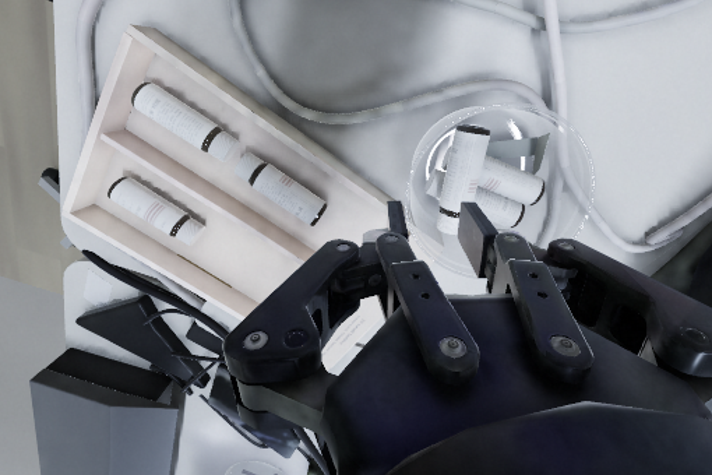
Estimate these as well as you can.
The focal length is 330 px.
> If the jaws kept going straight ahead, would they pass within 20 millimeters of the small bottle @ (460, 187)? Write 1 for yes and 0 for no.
0
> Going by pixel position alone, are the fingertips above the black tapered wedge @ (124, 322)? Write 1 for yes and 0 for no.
1.
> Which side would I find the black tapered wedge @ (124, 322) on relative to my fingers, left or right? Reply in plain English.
Left, that's it.
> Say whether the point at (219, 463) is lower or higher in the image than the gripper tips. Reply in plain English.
In the image, the point at (219, 463) appears lower than the gripper tips.
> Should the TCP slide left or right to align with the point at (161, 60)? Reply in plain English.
From what I can see, left.
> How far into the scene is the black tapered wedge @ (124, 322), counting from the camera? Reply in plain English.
347 millimeters.
